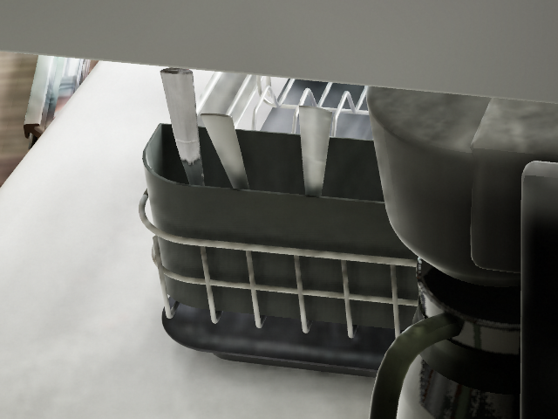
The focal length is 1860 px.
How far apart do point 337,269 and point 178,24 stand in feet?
1.842

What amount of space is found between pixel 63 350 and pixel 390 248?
0.265 metres

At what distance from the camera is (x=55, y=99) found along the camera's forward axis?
5.481 ft

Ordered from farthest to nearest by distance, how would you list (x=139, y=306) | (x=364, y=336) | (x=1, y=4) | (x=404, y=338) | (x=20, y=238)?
(x=20, y=238)
(x=139, y=306)
(x=364, y=336)
(x=404, y=338)
(x=1, y=4)

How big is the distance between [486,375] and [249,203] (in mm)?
233

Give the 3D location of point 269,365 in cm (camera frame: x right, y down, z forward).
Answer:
(-0.6, 10.4, 123.7)

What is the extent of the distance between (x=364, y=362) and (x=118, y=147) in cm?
38.4

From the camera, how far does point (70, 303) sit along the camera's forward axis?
4.312 feet

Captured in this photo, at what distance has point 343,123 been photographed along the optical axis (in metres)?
1.453

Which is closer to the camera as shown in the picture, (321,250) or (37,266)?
(321,250)

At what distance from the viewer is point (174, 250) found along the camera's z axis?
1.184 meters

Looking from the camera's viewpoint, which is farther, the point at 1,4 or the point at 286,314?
the point at 286,314

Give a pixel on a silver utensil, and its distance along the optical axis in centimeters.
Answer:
(187,110), 110.0 centimeters

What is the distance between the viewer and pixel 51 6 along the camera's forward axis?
2.019 ft

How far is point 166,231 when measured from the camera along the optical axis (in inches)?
46.42

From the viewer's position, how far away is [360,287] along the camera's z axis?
1.158 m

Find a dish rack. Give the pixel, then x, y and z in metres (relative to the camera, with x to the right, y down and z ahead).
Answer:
(160, 234), at (-0.074, 0.016, 1.162)

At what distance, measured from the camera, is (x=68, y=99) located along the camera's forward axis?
164.4 centimetres

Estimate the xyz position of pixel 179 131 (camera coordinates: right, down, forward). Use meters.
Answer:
(-0.060, -0.047, 1.114)
